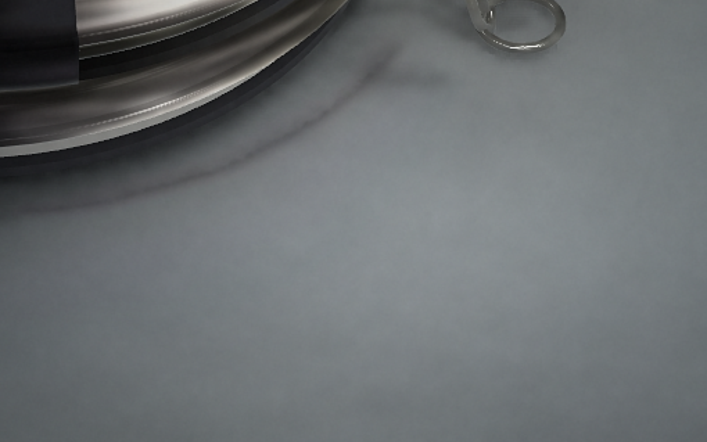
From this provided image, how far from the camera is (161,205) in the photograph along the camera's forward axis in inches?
16.60

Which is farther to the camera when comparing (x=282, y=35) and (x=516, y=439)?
(x=282, y=35)

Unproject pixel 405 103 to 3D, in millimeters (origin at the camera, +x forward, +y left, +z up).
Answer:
(439, -9, 20)

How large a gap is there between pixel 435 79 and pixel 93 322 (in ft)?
0.261

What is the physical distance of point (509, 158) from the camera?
43.0cm

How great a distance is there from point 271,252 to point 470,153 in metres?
0.041

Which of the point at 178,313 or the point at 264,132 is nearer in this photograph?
the point at 178,313

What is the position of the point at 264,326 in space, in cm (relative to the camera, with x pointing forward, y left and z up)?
(40.3, 1.4, -1.7)

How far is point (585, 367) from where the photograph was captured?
398mm

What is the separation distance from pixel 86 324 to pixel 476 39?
3.67 inches

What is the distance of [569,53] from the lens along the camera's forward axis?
0.448 m

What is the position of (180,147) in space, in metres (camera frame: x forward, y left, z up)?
(0.431, 0.029, 0.012)

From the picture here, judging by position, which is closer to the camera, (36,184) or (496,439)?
(496,439)

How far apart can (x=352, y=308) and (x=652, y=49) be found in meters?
0.081

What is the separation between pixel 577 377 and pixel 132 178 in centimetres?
8.4

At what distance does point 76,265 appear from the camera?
1.352 ft

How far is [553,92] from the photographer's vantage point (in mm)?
441

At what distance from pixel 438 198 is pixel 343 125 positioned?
0.024 meters

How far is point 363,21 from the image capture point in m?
0.454

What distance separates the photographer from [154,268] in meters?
0.412

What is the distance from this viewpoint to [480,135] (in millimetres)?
434
